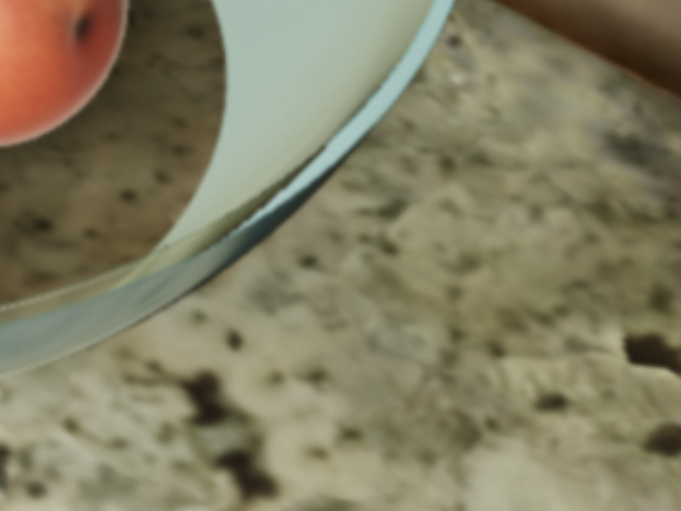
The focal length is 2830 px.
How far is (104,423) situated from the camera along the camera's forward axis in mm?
605

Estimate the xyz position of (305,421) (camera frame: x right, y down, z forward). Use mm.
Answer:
(-8, 36, 612)

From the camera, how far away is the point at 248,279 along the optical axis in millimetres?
638

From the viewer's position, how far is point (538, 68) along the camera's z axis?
2.286 feet

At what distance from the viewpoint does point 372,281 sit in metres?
0.642

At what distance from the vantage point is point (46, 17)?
1.975ft

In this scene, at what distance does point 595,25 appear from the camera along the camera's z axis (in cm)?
93.6

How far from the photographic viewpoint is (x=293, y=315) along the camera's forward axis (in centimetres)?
63.2

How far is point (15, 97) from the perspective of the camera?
606 mm

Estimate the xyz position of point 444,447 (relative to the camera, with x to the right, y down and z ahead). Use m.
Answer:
(0.023, 0.041, 0.611)

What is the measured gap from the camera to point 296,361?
62.3cm
